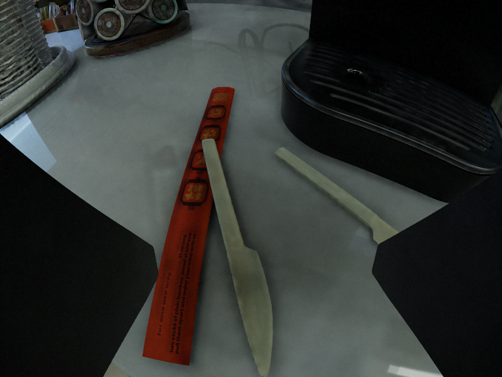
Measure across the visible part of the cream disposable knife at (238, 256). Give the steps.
Physical size ≈ 1.6 cm
Opposite edges: (228, 259), (257, 252)
Size in the image = sqrt((257 - 228)^2 + (259 - 252)^2) = 30 px
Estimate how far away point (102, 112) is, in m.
0.226
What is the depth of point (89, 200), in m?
0.159
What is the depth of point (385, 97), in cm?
16.4
